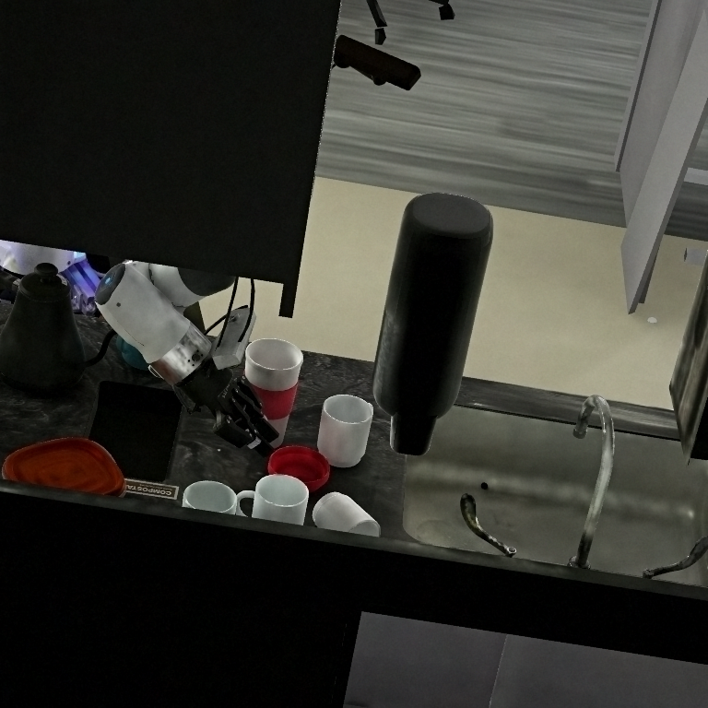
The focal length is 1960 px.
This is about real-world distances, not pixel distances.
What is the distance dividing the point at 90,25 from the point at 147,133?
15.4cm

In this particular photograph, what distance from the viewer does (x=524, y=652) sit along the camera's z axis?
364.0 centimetres

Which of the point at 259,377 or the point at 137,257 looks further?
the point at 259,377

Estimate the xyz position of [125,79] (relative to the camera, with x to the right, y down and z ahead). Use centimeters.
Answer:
(-27.8, -33.4, 239.3)

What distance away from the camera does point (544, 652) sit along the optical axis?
3637mm

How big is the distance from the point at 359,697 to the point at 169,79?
167.6 centimetres

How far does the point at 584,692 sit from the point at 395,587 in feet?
3.294

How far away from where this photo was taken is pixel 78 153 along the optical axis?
2452 millimetres

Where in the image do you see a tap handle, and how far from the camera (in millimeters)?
(474, 525), 2900 millimeters

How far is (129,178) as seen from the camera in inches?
97.11

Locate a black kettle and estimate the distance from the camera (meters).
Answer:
[31,352], 3.093 meters

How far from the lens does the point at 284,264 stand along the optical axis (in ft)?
8.272

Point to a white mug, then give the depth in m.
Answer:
(341,437), 3.042 m

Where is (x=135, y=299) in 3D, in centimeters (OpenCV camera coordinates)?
(-31.4, -7.9, 281.8)

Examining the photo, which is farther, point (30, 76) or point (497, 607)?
point (497, 607)

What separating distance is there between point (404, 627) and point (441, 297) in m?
1.236

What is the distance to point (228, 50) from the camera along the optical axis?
2.364 metres

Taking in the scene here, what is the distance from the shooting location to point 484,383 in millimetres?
3346

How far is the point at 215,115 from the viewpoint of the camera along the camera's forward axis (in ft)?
7.914

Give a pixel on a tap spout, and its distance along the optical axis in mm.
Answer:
(605, 419), 2781 mm
